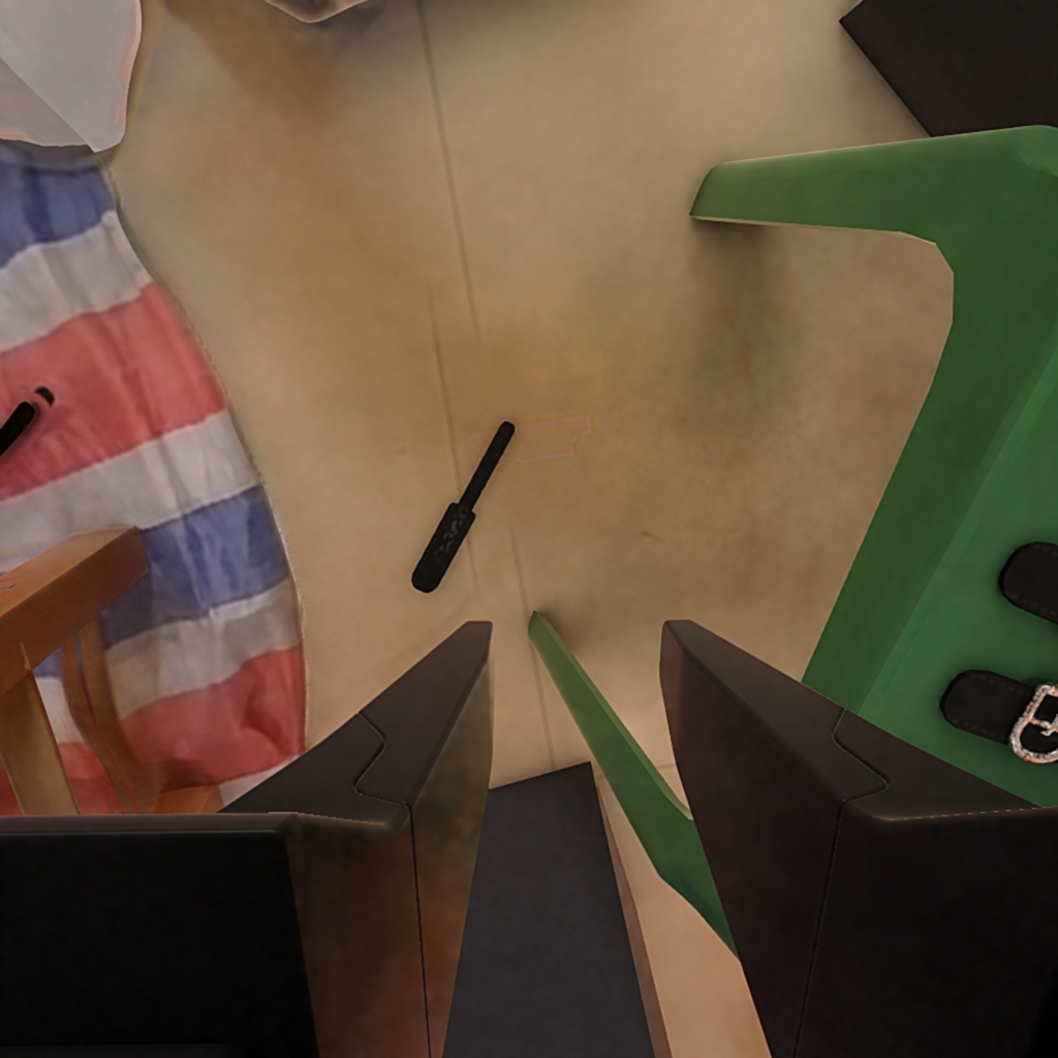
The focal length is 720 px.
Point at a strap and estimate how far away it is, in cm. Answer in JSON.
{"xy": [978, 707], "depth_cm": 20.1}
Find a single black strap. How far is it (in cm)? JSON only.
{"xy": [446, 551], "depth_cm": 47.3}
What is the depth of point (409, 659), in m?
0.498
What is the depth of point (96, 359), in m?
0.419
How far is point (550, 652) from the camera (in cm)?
44.1
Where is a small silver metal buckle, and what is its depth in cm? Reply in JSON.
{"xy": [1012, 740], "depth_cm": 20.2}
